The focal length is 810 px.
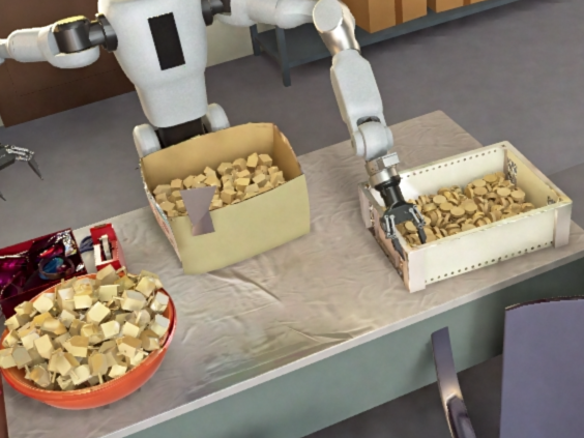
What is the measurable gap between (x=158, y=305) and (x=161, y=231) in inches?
20.45

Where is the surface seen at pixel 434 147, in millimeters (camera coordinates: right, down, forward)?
(443, -222, 2519)

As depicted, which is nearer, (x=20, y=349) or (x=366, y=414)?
(x=20, y=349)

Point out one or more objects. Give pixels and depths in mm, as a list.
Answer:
- white plastic crate (509, 236): 2016 mm
- carton (275, 215): 2150 mm

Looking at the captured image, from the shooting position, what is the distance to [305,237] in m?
2.236

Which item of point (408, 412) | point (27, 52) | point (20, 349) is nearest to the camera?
point (20, 349)

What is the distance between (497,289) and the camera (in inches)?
79.02

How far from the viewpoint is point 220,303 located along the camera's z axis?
6.767 ft

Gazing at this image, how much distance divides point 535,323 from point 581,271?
37.2 centimetres

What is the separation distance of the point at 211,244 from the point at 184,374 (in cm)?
37.4

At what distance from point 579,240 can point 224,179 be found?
99.4 centimetres

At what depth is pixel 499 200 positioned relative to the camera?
2198 mm

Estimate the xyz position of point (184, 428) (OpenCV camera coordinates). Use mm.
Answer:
(-243, 475, 1854)

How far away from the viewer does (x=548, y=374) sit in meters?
1.867

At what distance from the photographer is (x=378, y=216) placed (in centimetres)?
213.3

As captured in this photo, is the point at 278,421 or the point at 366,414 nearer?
the point at 278,421

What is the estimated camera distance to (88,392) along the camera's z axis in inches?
67.29

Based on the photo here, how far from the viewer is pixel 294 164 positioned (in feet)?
7.370
